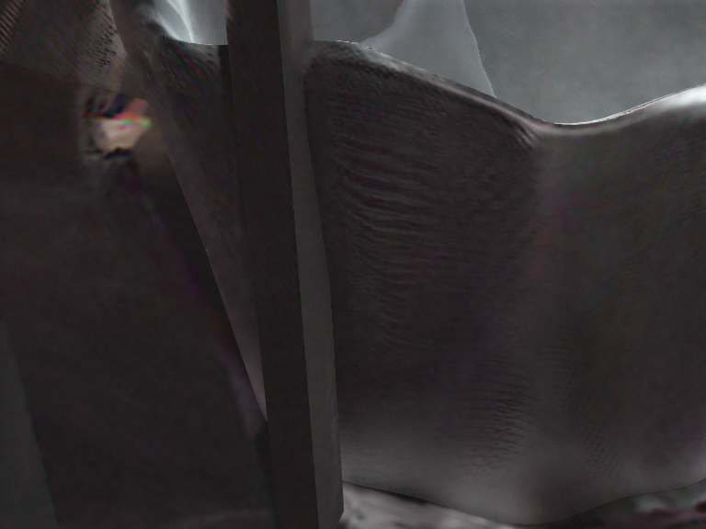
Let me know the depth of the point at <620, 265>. That's 92.1 centimeters.
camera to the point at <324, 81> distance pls I'd say 85.5 centimeters.
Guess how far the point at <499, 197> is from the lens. I'd estimate 87.5 centimeters.
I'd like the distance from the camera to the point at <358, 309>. Depth: 98.7 centimeters.
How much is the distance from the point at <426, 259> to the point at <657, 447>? Straight line: 21.4 centimeters.
